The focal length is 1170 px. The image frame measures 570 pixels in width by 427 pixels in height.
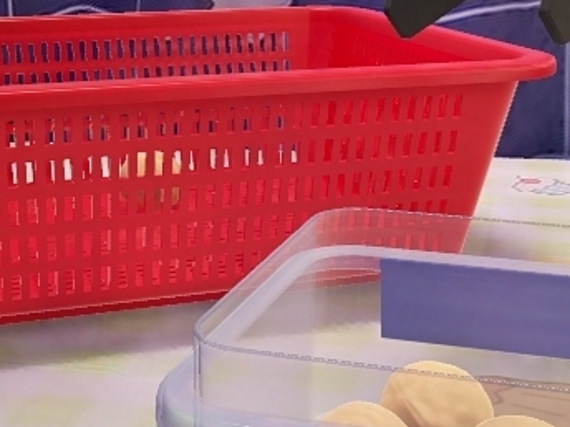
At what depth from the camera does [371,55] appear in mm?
681

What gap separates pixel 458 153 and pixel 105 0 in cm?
38.6

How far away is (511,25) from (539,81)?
45 mm

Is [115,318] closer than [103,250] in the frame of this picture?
Yes

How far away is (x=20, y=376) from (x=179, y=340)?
0.224 feet

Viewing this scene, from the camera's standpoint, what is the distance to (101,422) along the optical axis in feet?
1.332

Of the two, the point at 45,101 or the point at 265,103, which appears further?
the point at 265,103

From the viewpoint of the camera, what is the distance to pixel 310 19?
2.392 feet

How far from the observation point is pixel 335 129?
1.634ft

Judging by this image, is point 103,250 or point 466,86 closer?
point 466,86

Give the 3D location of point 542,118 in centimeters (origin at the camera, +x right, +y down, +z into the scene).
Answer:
(17.8, -6.6, 80.6)

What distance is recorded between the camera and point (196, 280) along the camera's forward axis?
1.676 feet

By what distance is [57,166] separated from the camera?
0.464m

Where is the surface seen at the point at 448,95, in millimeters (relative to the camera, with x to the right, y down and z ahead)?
(71, -52, 509)

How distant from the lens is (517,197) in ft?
2.302

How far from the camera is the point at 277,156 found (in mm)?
726

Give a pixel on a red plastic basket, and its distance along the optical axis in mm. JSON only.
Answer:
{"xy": [7, 252], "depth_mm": 474}

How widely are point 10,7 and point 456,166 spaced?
0.417 m
